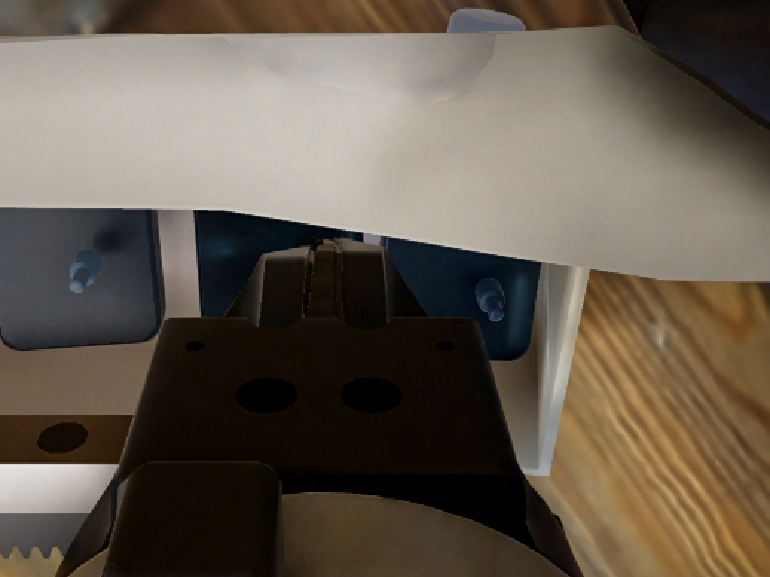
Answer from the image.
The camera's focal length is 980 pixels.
- Project the fingertip-to-pixel (739,15) vector onto the approach axis: how long is it (cm)? Number only.
= 29.2
- How far is pixel (216,207) from where the fingertips are (cm)? Number only.
= 2.9
- How far must I translate sideways so my jaws align with pixel (739,15) (cm)? Number only. Use signs: + is right.
= +19.8
